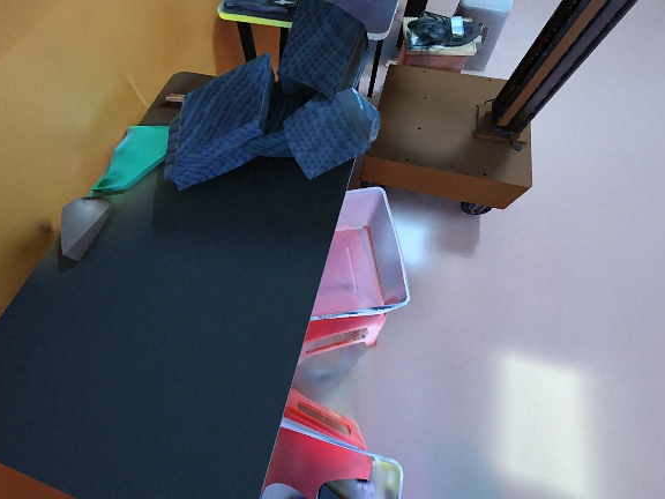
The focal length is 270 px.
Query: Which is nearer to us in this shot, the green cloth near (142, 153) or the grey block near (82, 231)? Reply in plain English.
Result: Comparing the green cloth near (142, 153) and the grey block near (82, 231), the smaller distance from the camera belongs to the grey block.
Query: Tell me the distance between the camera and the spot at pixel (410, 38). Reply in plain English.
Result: As far as I can tell, the spot at pixel (410, 38) is 51.4 in from the camera.
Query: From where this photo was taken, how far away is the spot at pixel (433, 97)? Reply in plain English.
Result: The depth of the spot at pixel (433, 97) is 48.9 in.
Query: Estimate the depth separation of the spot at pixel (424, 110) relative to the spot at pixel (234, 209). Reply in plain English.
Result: Seen from the camera, the spot at pixel (424, 110) lies further off than the spot at pixel (234, 209) by about 28.5 in.
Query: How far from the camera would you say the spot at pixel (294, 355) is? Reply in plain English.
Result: The distance from the camera to the spot at pixel (294, 355) is 15.6 in.
